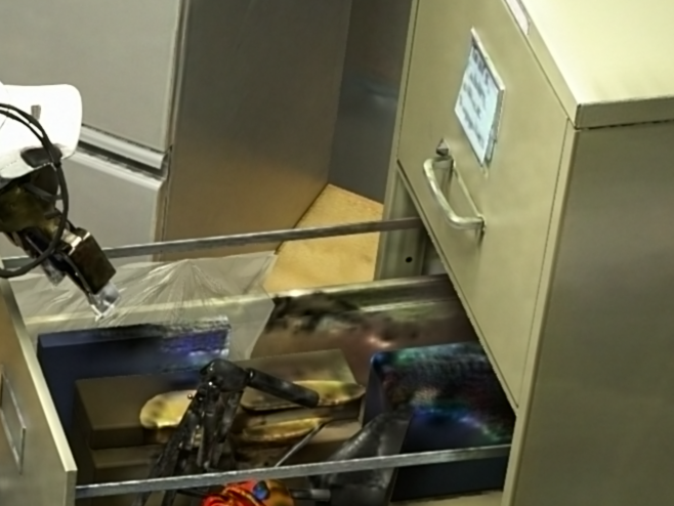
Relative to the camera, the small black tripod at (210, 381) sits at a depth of 3.4 m.
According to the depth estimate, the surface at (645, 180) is 3.2 m from the camera.
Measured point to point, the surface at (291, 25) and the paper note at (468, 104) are 0.6 m apart.
